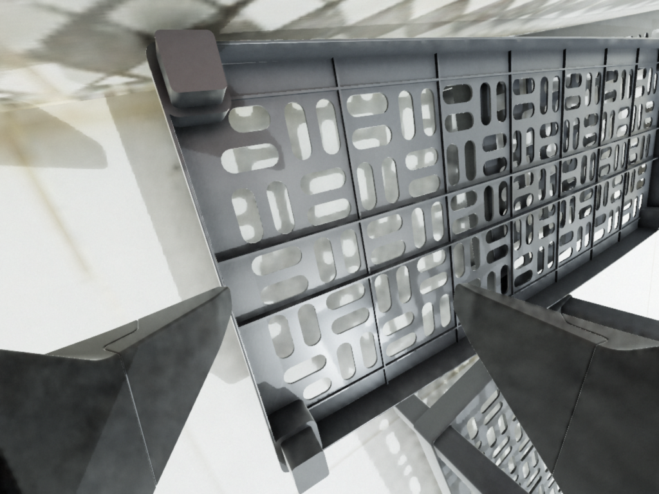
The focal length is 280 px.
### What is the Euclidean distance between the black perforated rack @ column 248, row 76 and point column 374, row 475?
Around 14 inches.

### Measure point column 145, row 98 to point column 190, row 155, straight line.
Around 2 inches.

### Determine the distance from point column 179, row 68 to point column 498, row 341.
Around 5 inches.

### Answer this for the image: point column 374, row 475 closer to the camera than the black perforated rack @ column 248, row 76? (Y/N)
N.

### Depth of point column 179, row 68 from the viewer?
Around 4 inches.

